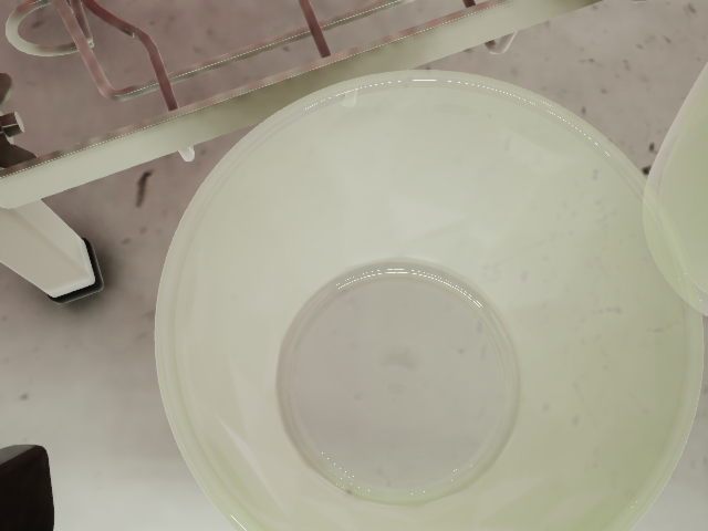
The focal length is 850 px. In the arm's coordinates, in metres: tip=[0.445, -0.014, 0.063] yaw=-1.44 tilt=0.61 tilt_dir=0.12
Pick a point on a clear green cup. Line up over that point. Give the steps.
Clear green cup: at (512, 256)
Spot straight below the gripper: (379, 483)
Gap right in the picture: about 0.028 m
Gap up in the picture: about 0.048 m
Picture right, in the arm's axes = (cos(yaw), sin(yaw)) = (cos(-1.44), sin(-1.44)) = (0.130, -0.991)
Picture up, in the arm's axes = (-sin(yaw), cos(yaw)) = (0.991, 0.130)
Move = gap right * picture right + gap up * picture up = 0.028 * (0.130, -0.991) + 0.048 * (0.991, 0.130) = (0.051, -0.022) m
Goal = tip + move = (0.445, -0.014) + (0.051, -0.022) = (0.496, -0.036) m
Length of the move = sqrt(0.051^2 + (-0.022)^2) = 0.056 m
Lined up before the move (within 0.02 m)? 0.056 >= 0.02, so no
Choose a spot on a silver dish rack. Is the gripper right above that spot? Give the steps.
Silver dish rack: at (33, 248)
Spot straight below the gripper: (379, 483)
Gap right in the picture: about -0.073 m
Gap up in the picture: about 0.049 m
Picture right, in the arm's axes = (cos(yaw), sin(yaw)) = (cos(-1.44), sin(-1.44)) = (0.130, -0.991)
Picture up, in the arm's axes = (-sin(yaw), cos(yaw)) = (0.991, 0.130)
Move = gap right * picture right + gap up * picture up = -0.073 * (0.130, -0.991) + 0.049 * (0.991, 0.130) = (0.039, 0.079) m
Goal = tip + move = (0.445, -0.014) + (0.039, 0.079) = (0.484, 0.065) m
Length of the move = sqrt(0.039^2 + 0.079^2) = 0.088 m
Lined up (within 0.02 m)? 0.088 >= 0.02, so no
